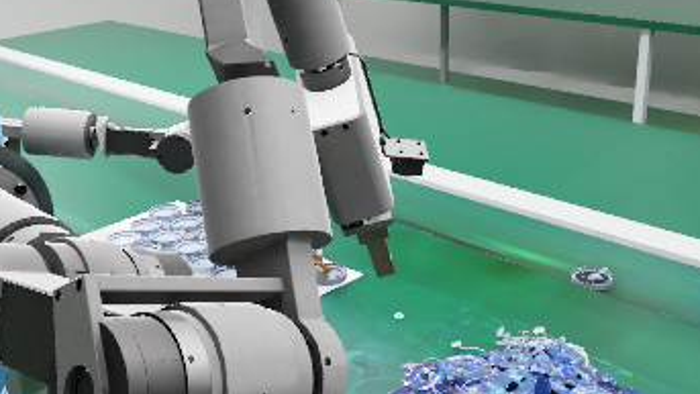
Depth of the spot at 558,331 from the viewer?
1245 mm

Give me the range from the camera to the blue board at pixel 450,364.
1036 mm

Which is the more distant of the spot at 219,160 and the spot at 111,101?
the spot at 111,101

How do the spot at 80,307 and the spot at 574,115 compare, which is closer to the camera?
the spot at 80,307

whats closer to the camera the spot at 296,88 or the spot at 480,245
the spot at 296,88

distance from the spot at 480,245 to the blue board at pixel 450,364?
538 mm

